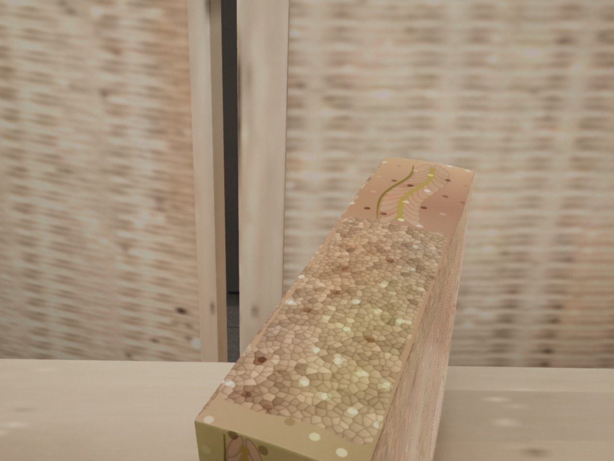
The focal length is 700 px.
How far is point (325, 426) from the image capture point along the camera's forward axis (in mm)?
133

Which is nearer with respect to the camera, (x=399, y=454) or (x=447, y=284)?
(x=399, y=454)

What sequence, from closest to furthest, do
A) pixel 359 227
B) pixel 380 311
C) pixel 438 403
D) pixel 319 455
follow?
pixel 319 455, pixel 380 311, pixel 359 227, pixel 438 403

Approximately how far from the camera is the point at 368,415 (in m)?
0.14

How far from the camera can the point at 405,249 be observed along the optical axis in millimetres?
200

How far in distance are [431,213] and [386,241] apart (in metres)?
0.03

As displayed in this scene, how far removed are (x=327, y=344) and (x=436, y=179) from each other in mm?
111

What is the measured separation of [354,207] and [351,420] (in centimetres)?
10.3

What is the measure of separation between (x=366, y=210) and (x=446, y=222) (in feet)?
0.08

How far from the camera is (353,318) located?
0.547 feet

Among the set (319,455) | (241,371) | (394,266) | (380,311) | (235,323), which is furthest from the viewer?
(235,323)

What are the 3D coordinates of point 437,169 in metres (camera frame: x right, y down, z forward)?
(0.048, -0.022, 0.259)

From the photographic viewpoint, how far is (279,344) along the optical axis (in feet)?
0.52

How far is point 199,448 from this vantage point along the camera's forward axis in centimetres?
13.8

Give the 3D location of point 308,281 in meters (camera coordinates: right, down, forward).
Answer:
(0.000, 0.013, 0.183)

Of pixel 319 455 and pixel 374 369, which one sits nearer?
pixel 319 455

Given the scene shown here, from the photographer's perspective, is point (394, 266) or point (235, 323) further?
point (235, 323)

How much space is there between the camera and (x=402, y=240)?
0.20m

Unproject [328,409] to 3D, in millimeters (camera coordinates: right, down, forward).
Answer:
(4, 35, 138)

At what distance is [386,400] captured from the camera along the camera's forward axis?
0.462 ft

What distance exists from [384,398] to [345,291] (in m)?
0.04

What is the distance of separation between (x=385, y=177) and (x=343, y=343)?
106 millimetres

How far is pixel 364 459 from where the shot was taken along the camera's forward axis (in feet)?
0.41
